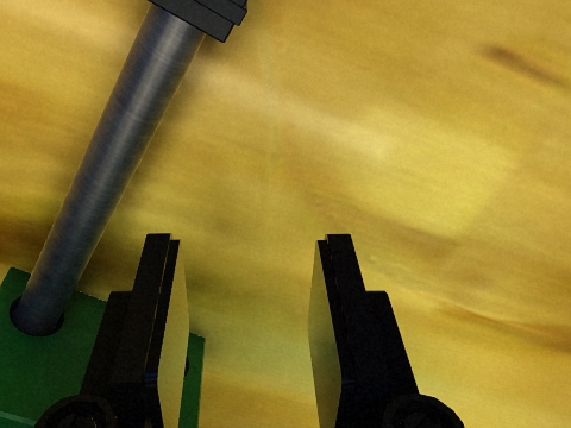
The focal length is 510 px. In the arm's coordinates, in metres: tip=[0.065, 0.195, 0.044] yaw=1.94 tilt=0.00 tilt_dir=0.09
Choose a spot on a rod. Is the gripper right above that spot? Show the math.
Rod: pixel (138, 83)
Going straight down, the gripper lands at: (247, 170)
Gap right in the image ≈ -0.025 m
Gap up in the image ≈ 0.038 m
Image right, in the arm's axes = (cos(yaw), sin(yaw)) = (cos(1.94), sin(1.94)) = (-0.361, 0.933)
Image up, in the arm's axes = (-sin(yaw), cos(yaw)) = (-0.933, -0.361)
Move = gap right * image right + gap up * image up = -0.025 * (-0.361, 0.933) + 0.038 * (-0.933, -0.361) = (-0.026, -0.037) m
Target = tip + move = (0.065, 0.195) + (-0.026, -0.037) = (0.039, 0.158) m
Length of the move = sqrt((-0.026)^2 + (-0.037)^2) = 0.045 m
Lined up (within 0.02 m)? 0.045 >= 0.02, so no
